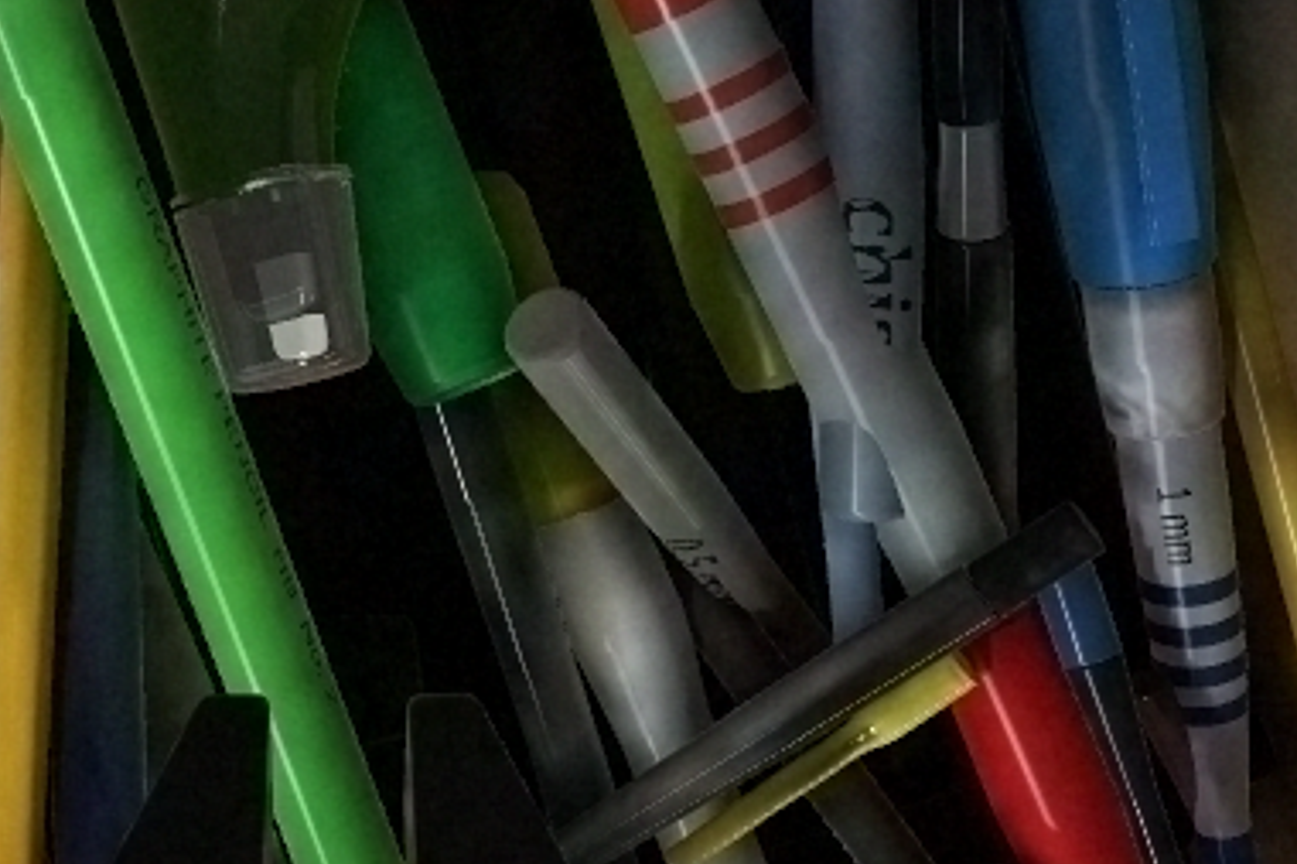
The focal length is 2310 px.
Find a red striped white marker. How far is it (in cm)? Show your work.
Position in the image: (762, 131)
Edge pixels: (737, 253), (839, 205)
Size in the image = √((839 − 737)² + (253 − 205)²) = 113 px
Real size ≈ 1.0 cm
Distance = focal length × real size ÷ size in the image = 2310 × 1.0 ÷ 113 = 20.4 cm
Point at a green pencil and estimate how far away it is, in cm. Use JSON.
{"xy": [162, 336], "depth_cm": 19.1}
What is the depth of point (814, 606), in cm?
24.1
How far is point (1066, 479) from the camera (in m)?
0.236
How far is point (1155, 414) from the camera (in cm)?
21.0
